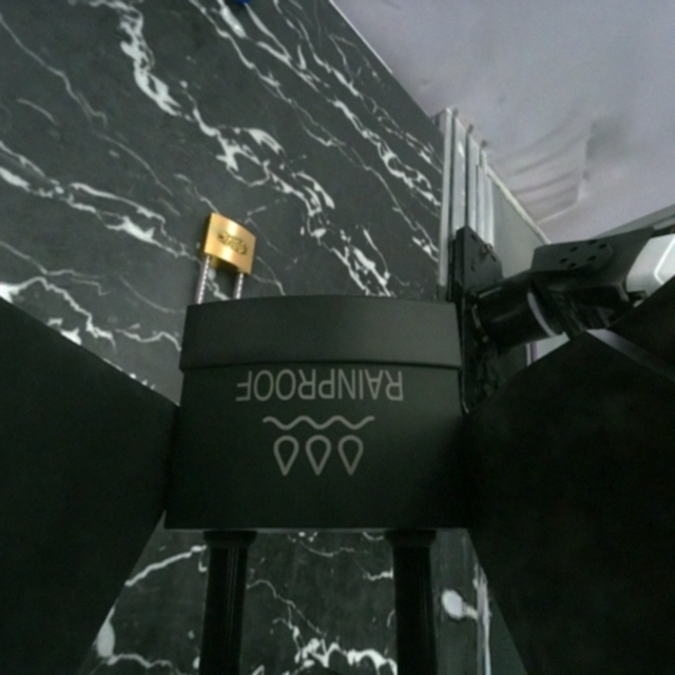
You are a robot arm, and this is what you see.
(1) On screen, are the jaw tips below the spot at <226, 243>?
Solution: yes
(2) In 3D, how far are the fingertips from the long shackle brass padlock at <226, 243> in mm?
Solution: 180 mm
